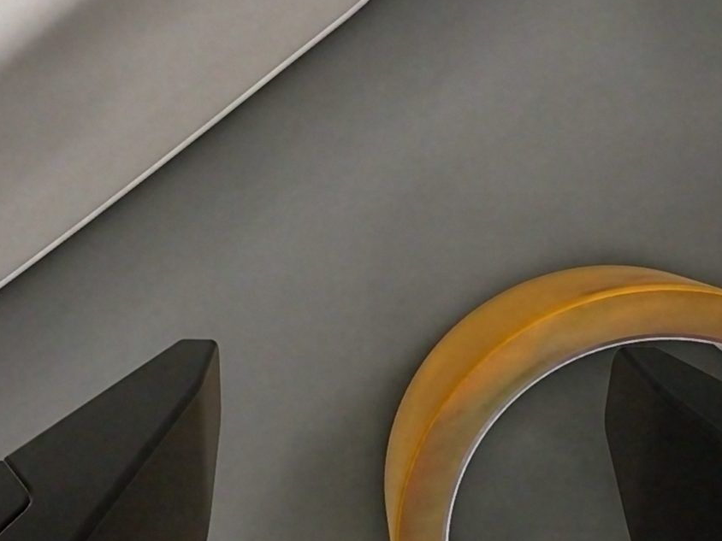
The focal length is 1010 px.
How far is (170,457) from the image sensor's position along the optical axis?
85 millimetres

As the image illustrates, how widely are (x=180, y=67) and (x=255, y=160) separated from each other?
0.045 metres

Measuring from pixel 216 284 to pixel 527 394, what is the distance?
2.82 inches

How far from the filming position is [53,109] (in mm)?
152

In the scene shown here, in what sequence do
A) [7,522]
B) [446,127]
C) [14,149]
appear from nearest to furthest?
[7,522], [14,149], [446,127]

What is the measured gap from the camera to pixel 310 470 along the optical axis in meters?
0.222

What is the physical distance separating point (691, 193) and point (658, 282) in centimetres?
4.2

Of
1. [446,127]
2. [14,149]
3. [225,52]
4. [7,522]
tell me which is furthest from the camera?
[446,127]

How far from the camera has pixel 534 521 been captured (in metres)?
0.225

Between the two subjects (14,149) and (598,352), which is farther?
(598,352)

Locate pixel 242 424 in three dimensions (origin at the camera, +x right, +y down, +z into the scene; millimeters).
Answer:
(-26, 34, 221)

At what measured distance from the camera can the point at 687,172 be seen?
21.8 centimetres

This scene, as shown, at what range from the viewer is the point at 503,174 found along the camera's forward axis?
217mm

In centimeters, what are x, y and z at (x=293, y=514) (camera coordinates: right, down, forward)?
(-1.5, 5.4, 22.3)

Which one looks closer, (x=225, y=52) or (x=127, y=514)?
(x=127, y=514)

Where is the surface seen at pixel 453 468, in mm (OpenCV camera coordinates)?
(16, 35, 181)

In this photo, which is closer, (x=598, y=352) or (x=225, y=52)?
(x=225, y=52)

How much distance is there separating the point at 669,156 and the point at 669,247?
1.9cm

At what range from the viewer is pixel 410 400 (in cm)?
20.9

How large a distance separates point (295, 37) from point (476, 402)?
3.14 inches

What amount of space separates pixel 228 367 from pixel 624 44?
108 millimetres

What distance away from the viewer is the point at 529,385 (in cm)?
18.0

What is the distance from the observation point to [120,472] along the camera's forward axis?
0.244ft
